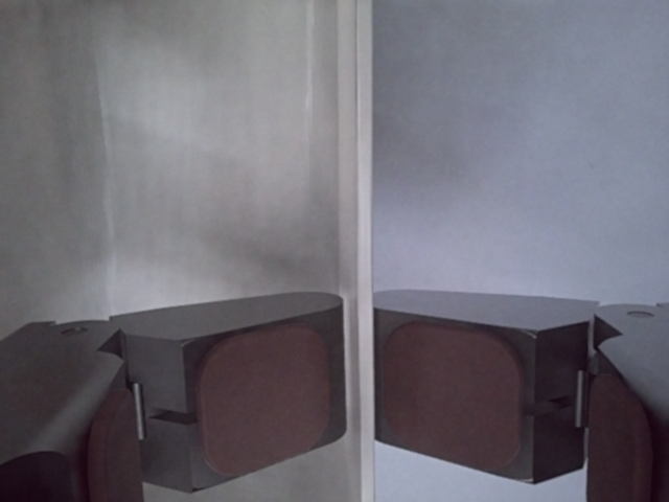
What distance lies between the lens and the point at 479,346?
125 millimetres

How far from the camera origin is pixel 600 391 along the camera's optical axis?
101mm

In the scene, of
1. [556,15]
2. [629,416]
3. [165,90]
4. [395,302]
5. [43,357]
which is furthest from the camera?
[556,15]

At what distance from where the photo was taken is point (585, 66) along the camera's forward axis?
0.839ft

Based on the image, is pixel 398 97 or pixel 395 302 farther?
pixel 398 97

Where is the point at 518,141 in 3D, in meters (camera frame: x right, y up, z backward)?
(0.079, 0.047, -0.263)

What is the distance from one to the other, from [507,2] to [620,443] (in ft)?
0.68

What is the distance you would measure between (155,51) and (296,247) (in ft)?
0.25

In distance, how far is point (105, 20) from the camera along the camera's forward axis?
185 millimetres

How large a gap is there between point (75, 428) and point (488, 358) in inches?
3.05

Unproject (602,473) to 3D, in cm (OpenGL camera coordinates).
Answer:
(4.3, -3.6, -10.0)

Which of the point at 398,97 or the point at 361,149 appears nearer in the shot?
the point at 361,149

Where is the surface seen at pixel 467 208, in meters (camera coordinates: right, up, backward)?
(0.058, 0.019, -0.270)

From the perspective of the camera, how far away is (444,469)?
0.991 ft

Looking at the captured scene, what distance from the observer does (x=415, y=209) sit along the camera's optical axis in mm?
270

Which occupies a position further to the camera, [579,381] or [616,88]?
[616,88]

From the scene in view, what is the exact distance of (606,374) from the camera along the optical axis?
0.334 ft

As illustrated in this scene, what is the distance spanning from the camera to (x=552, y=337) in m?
0.12

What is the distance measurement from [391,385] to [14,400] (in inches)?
3.05

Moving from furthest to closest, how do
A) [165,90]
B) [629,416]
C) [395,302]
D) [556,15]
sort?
[556,15], [165,90], [395,302], [629,416]

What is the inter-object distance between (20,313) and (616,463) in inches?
5.75

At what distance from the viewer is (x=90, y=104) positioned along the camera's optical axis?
0.629ft

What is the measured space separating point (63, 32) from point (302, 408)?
13.1 cm
